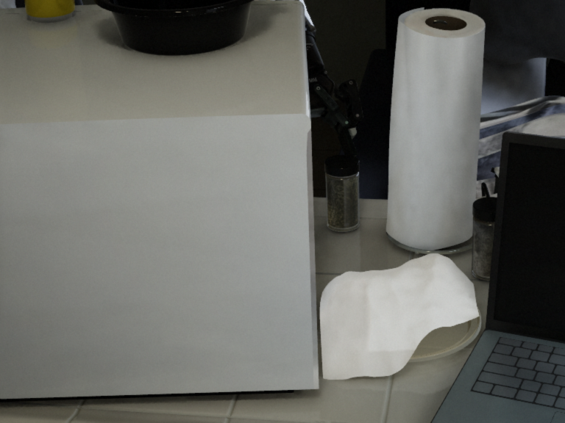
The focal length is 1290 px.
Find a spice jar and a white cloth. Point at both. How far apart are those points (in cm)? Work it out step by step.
Spice jar: pixel (339, 186), depth ≈ 160.6 cm
White cloth: pixel (363, 305), depth ≈ 136.0 cm
Gap across the image ≈ 13.0 cm
Depth gap = 160.6 - 136.0 = 24.6 cm
Straight-line distance = √(gap across the image² + depth gap²) = √(13.0² + 24.6²) = 27.8 cm
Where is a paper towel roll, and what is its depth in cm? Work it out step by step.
Pixel: (418, 219)
Opposite edges: (390, 126), (479, 131)
Apparent span = √((479 - 390)² + (131 - 126)²) = 89 px
True span ≈ 10.6 cm
Depth = focal length × true span / apparent span = 1290 × 10.6 / 89 = 153.6 cm
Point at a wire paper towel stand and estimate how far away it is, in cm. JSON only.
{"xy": [417, 250], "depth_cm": 156.7}
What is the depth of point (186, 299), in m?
1.243
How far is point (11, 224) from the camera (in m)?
1.208
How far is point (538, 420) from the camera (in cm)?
121.4
